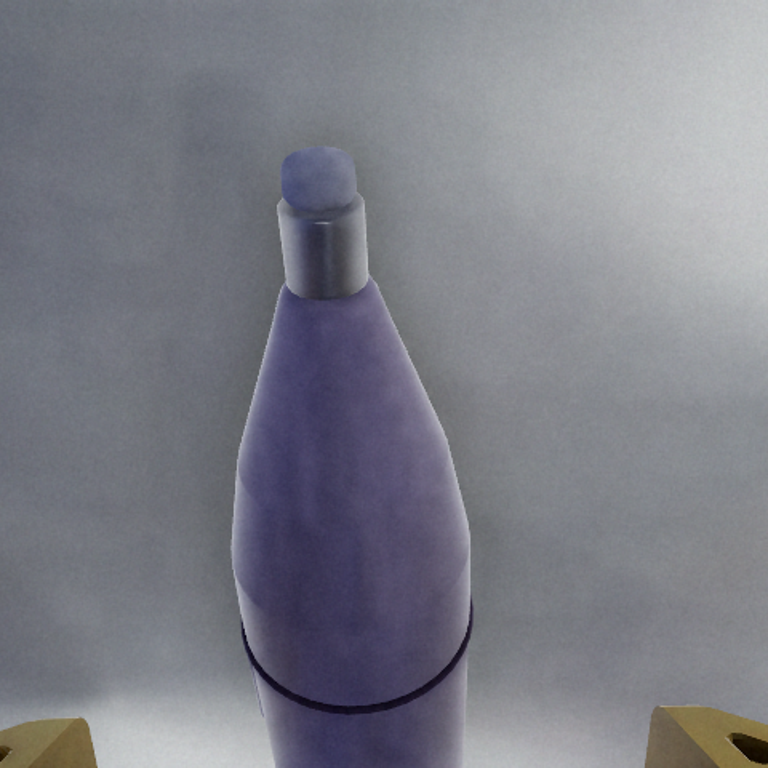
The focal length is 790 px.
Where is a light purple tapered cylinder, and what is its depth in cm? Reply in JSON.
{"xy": [372, 620], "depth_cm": 6.2}
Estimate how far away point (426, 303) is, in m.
0.070
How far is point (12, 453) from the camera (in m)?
0.079
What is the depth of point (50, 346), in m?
0.072
